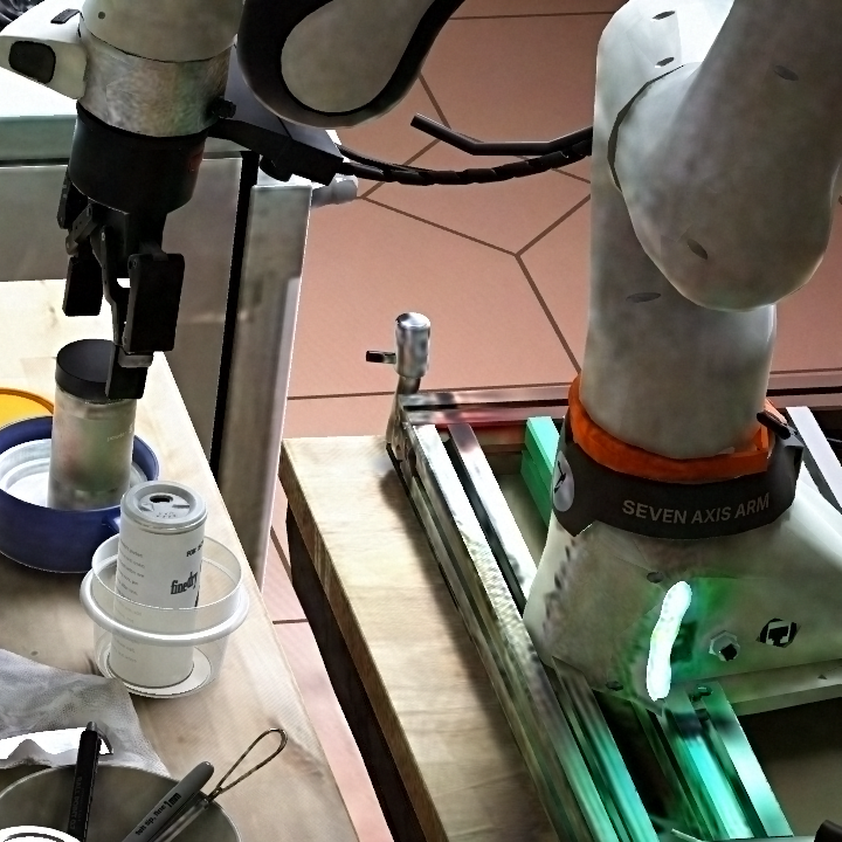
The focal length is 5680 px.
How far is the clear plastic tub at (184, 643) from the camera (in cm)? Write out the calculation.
Real span: about 9.0 cm
Edge pixels: (87, 615), (246, 617)
Span in pixels = sqrt((246 - 87)^2 + (617 - 615)^2) = 159 px
Distance = focal length * real span / span in pixels = 5680 * 9.0 / 159 = 321.5 cm
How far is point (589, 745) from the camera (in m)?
3.230
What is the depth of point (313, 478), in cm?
352.8
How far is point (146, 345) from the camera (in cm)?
320.5
